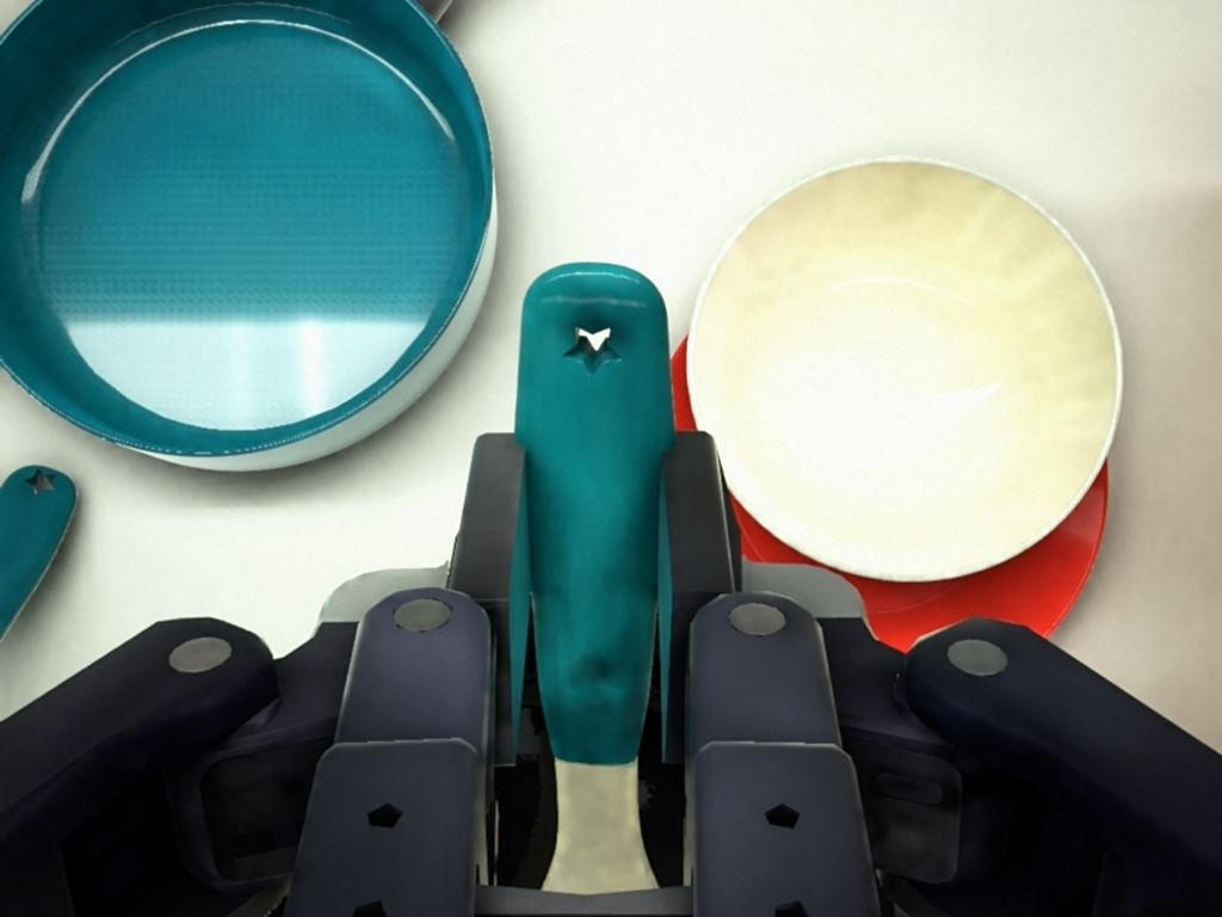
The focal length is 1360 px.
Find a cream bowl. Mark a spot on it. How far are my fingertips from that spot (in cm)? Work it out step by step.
Where the fingertips would meet: pixel (595, 505), depth ~ 16.7 cm
Cream bowl: pixel (825, 367), depth ~ 29.0 cm
Forward = object depth - fingertip depth = 29.0 - 16.7 = 12.3 cm
Right of the fingertips ~ 4.8 cm
Down from the fingertips ~ -2.5 cm
Distance = sqrt(forward**2 + right**2 + down**2) = sqrt(12.3**2 + 4.8**2 + (-2.5)**2) = 13.4 cm
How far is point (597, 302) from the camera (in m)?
0.14
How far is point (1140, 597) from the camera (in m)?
0.29
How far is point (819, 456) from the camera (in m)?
0.29
